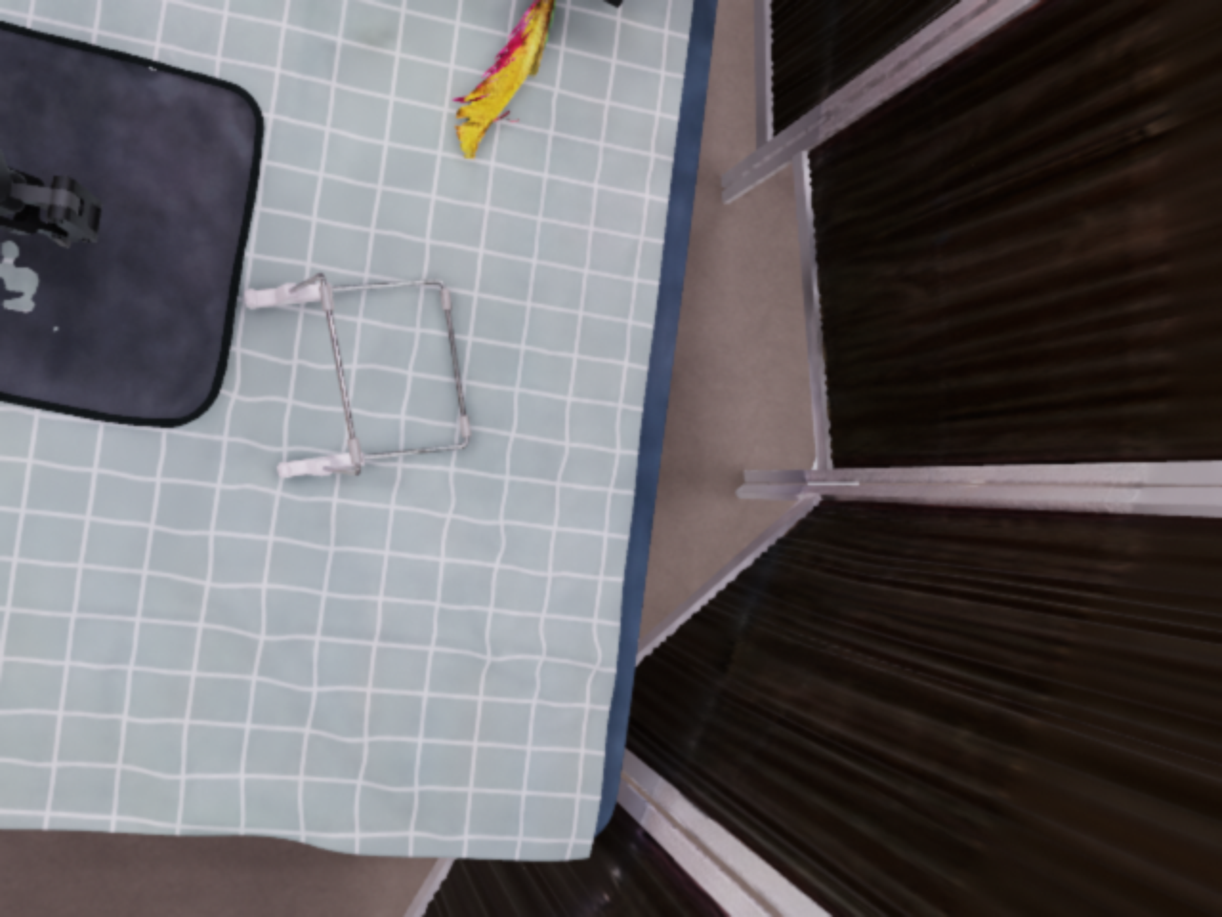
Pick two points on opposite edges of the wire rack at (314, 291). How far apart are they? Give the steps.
True size ≈ 14.6 cm
Edge pixels: (345, 284), (378, 458)
Size in the image = √((378 - 345)² + (458 - 284)²) = 177 px
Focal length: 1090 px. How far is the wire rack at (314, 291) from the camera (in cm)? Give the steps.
Depth = focal length · true size / size in the image = 1090 · 14.6 / 177 = 89.9 cm
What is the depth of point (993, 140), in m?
1.151
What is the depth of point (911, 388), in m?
1.336
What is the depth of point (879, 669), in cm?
105.4
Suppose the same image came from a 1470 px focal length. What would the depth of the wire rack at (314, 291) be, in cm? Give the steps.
Depth = focal length · true size / size in the image = 1470 · 14.6 / 177 = 121.3 cm
